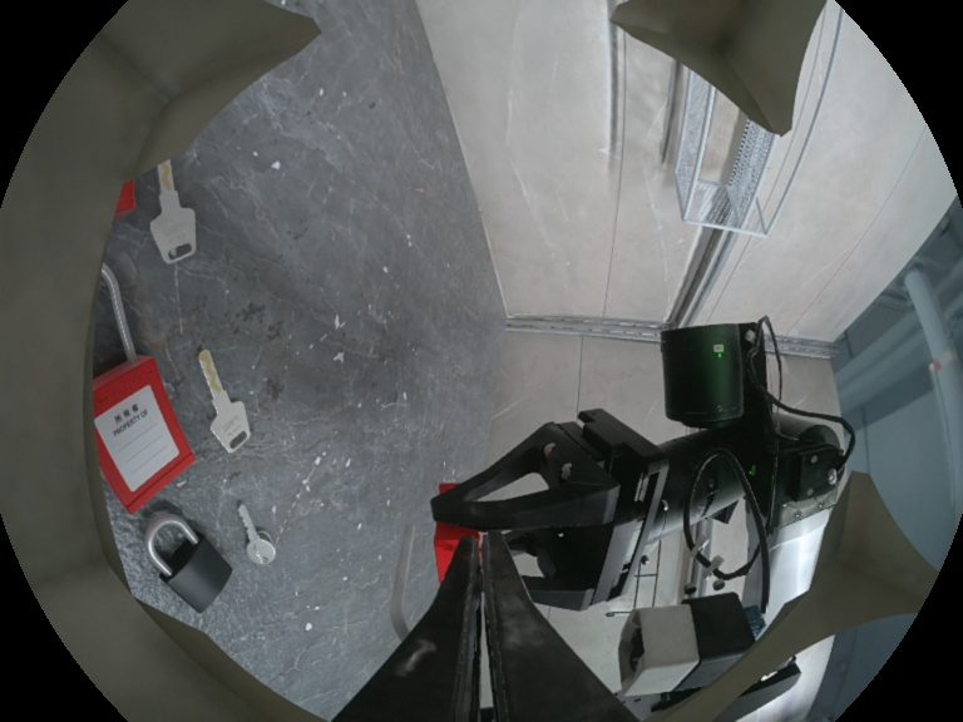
From the tips of the fingers, how far is it to the white wire basket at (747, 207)? A rough figure will do. 44 centimetres.
Looking down the gripper's axis, how far ahead of the tips is point (391, 154)? A rough figure will do. 25 centimetres.
sideways + vertical offset from gripper axis to point (157, 444)
A rough figure will do. 12 centimetres left, 3 centimetres up.
Based on the hand-eye camera, up or down to aim at point (391, 154)? Up.
What is the forward (approach-axis) distance from the jaw tips to point (464, 494)? A rough figure will do. 6 centimetres.
